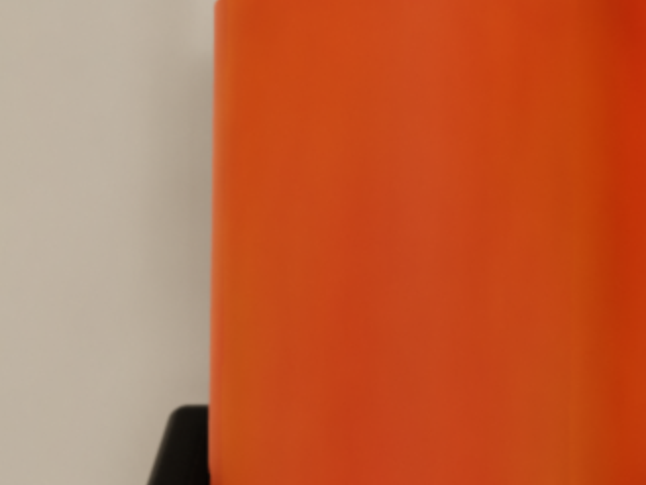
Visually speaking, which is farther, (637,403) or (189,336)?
(189,336)

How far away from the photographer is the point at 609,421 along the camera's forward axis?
116mm

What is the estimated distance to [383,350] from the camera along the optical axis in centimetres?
11.3

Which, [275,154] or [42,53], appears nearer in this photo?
[275,154]

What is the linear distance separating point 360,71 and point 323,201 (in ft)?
0.037

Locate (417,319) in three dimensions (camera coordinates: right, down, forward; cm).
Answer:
(0.8, 0.6, 11.2)

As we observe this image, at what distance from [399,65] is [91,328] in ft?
0.243

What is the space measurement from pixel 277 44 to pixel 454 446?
0.122 feet

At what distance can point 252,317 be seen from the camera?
0.121 m

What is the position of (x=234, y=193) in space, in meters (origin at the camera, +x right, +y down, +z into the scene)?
(-0.008, -0.004, 0.123)

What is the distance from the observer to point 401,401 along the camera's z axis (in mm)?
113

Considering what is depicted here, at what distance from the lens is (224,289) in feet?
0.412

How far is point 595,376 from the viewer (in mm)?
115

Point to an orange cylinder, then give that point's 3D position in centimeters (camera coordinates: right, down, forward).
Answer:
(364,273), at (0.3, 0.3, 11.4)

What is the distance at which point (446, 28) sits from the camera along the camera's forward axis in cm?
11.1

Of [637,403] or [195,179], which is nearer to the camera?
[637,403]

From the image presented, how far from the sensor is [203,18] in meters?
0.169

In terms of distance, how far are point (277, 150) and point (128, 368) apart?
6.2cm
